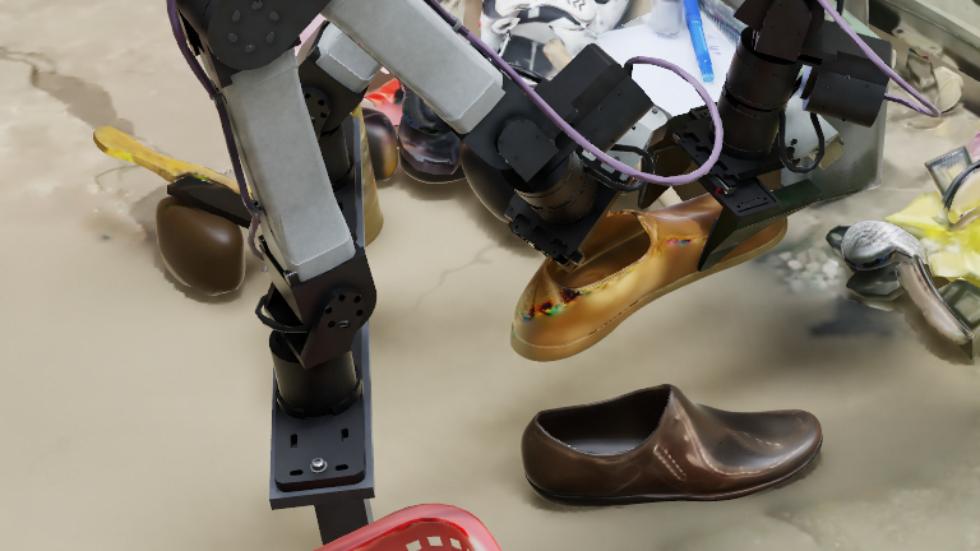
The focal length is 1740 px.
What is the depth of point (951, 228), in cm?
171.7
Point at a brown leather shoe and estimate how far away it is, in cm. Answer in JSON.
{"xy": [671, 466], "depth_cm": 152.2}
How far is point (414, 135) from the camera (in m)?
1.926
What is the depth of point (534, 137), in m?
1.314
